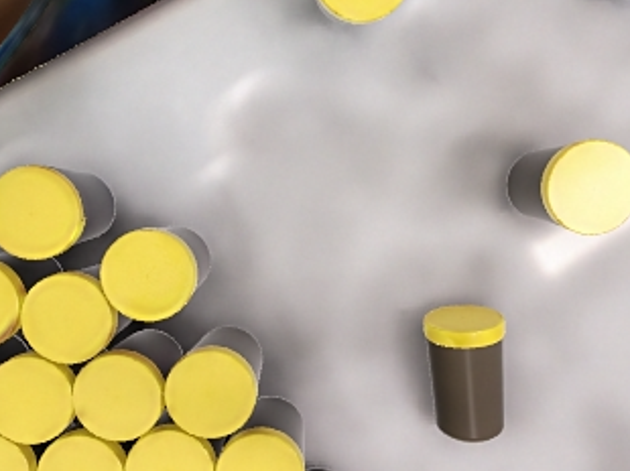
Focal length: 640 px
1. From this vantage point, how far off is the capped tube at (x=456, y=354)? Use cm.
24.2
2. How much more distant from the viewpoint is point (x=100, y=27) than point (x=393, y=193)? Use cm.
54.4
3. How far away does point (x=141, y=331) sit from the point where this was shot? Use cm.
27.2
4. How far apart are the capped tube at (x=456, y=354) and point (x=108, y=197) in real space, point to point? Use cm.
15.0
5. How far away from the viewer does point (x=108, y=197) sit? Use cm.
25.8
6. How far is point (x=502, y=27) to point (x=523, y=340)? Use cm.
13.0
7. Estimate how far from the lens point (x=502, y=27) is. Use cm.
24.5
